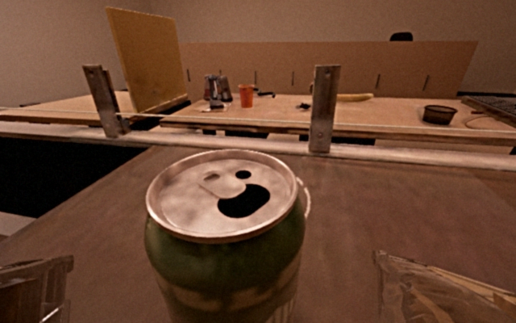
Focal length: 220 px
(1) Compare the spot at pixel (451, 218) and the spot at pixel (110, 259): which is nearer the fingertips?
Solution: the spot at pixel (110, 259)
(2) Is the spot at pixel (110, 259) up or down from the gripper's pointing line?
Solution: down
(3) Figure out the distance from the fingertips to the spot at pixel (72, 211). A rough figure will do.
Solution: 26 centimetres
